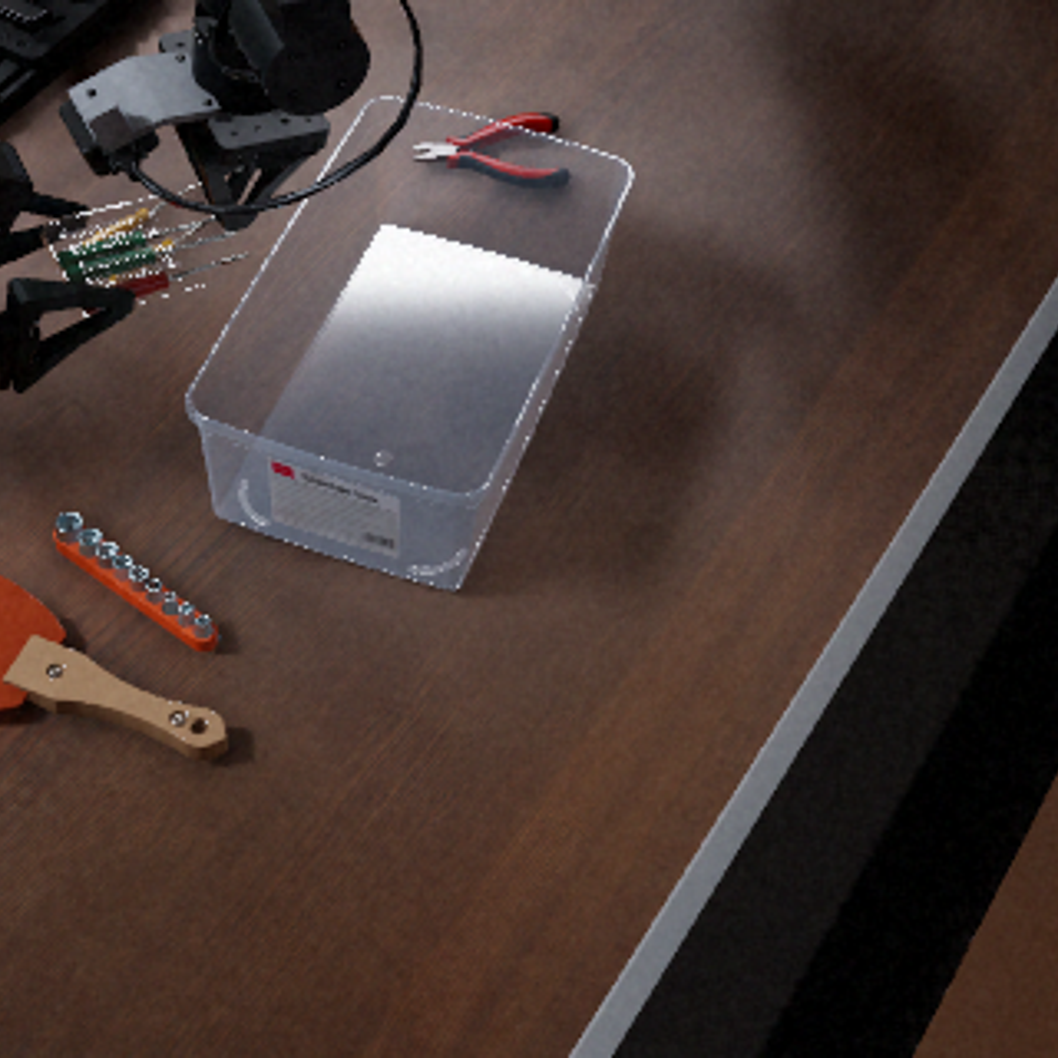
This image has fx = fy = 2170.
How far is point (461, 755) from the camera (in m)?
1.20
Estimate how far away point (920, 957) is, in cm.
69.6
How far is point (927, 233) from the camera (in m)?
1.50
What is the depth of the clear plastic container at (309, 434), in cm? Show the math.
Actual span ≈ 18.9 cm
Edges: (261, 266), (548, 396)
Span in the image = √((548 - 261)² + (396 - 266)²) = 315 px
Depth = focal length · actual span / span in the image = 2170 · 18.9 / 315 = 130.2 cm
